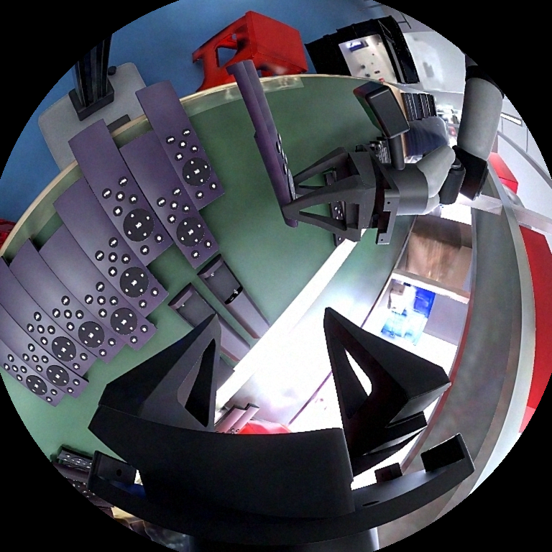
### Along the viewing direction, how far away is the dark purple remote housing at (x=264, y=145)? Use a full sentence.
The distance from the camera to the dark purple remote housing at (x=264, y=145) comes out to 13 cm.

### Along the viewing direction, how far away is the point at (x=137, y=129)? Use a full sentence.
The distance from the camera to the point at (x=137, y=129) comes out to 14 cm.

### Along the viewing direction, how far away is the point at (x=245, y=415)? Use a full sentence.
The distance from the camera to the point at (x=245, y=415) comes out to 36 cm.

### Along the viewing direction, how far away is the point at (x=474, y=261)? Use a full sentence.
The distance from the camera to the point at (x=474, y=261) comes out to 72 cm.

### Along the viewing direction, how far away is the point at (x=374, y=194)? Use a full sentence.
The distance from the camera to the point at (x=374, y=194) comes out to 14 cm.

